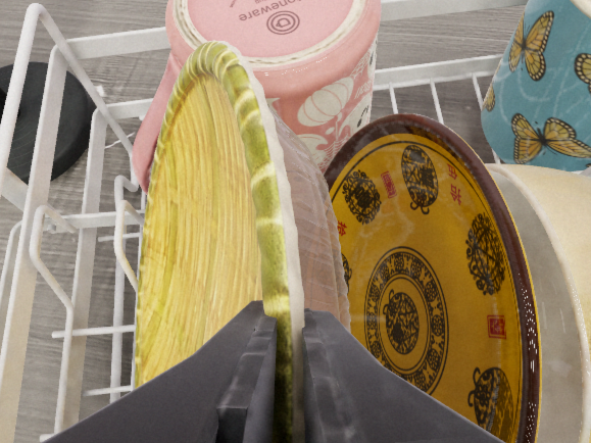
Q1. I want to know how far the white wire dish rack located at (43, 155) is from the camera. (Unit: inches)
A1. 9.5 inches

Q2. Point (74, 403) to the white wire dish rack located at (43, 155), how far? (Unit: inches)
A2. 4.8 inches

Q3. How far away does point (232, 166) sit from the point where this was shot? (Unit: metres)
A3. 0.150 metres

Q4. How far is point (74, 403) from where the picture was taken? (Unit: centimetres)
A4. 24.8 centimetres

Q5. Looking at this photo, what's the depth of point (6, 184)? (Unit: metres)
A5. 0.221 metres

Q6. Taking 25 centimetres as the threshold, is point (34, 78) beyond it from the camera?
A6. Yes

